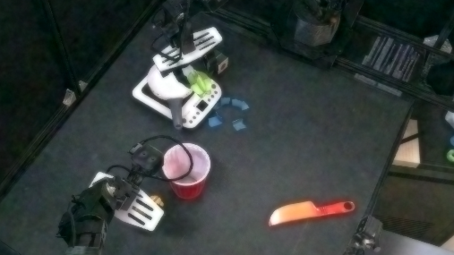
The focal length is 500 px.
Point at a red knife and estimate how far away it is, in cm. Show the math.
Location: (303, 209)
Edges: (270, 217), (352, 202)
Size in the image = sqrt((352 - 270)^2 + (217 - 202)^2) = 83 px
Real size: about 19.0 cm
Distance from the camera = focal length * real size / size in the image = 500 * 19.0 / 83 = 114.5 cm
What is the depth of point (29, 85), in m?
1.06
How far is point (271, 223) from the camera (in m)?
1.10
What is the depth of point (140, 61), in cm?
131.6
